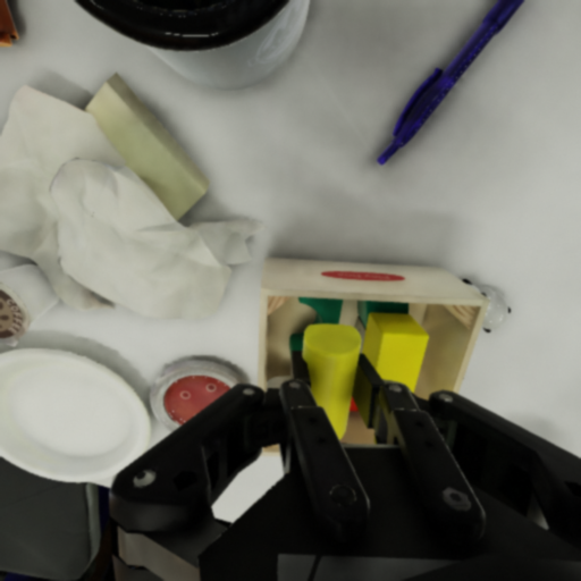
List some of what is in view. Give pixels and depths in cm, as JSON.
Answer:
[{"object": "white tissue", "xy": [48, 176], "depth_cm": 18.8}, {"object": "purple pen", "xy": [417, 116], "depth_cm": 18.0}]

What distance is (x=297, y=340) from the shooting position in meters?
0.235

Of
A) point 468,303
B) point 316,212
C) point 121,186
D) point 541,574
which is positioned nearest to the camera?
point 541,574

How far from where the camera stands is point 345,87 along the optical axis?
0.602 feet

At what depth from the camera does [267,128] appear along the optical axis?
0.628ft

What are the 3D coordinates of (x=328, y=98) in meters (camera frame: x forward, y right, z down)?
(0.185, 0.023, -0.118)

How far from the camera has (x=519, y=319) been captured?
250mm

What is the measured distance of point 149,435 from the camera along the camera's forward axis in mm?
274

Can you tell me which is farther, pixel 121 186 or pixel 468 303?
pixel 468 303

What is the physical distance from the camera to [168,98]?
0.184 meters

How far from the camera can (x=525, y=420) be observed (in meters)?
0.295

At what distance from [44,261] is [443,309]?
0.932ft

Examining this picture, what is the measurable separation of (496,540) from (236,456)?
80 millimetres

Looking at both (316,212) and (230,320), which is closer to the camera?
(316,212)

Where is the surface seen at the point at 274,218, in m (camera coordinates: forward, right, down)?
(0.213, -0.012, -0.051)

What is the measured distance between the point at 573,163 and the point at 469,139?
0.076 m

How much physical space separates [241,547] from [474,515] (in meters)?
0.049

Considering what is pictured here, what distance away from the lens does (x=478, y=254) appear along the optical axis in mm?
227
